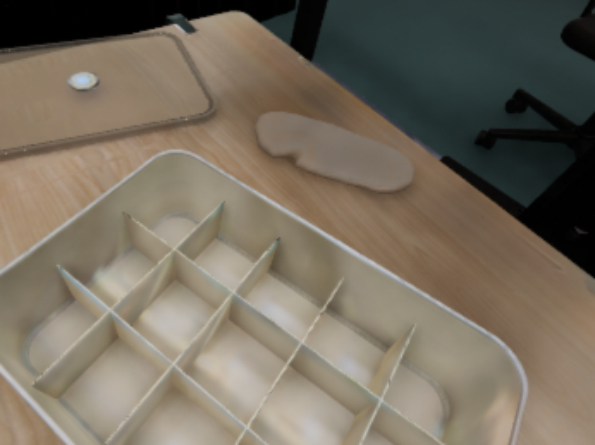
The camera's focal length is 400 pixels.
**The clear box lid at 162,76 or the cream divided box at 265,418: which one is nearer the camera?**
cream divided box

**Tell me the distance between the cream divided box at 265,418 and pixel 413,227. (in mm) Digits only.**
238

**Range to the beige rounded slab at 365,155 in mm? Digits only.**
466

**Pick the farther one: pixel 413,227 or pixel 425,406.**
pixel 413,227

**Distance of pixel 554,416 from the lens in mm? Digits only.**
343

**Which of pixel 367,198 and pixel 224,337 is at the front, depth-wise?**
pixel 224,337

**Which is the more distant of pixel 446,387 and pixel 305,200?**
pixel 305,200

